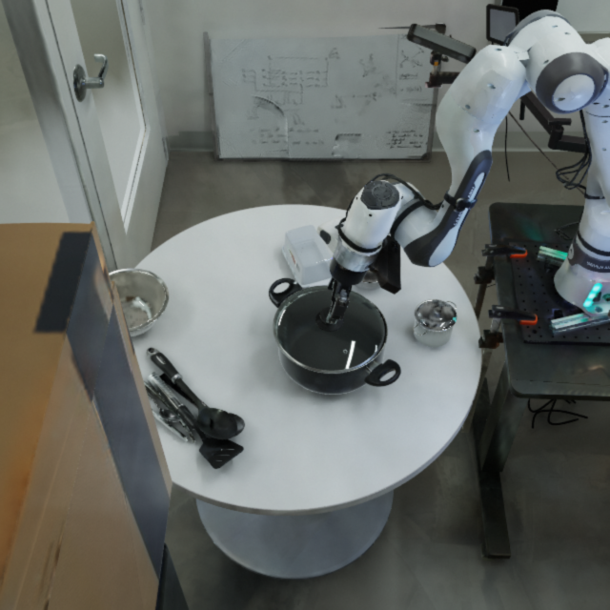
What is the direct line distance between the plastic container at <310, 267> and the kitchen utensils at <210, 445>? Answer: ~0.5 m
Compared with the whiteboard at <319, 77>, is the plastic container at <310, 267> closer to the camera? Reply YES or NO. Answer: YES
Distance of the whiteboard at <319, 77> relative to the shiny silver cookware at <432, 313>? Answer: ~1.6 m
Tell me how far it is between point <553, 247> and the black pot at <349, 380>. Answer: ~0.6 m
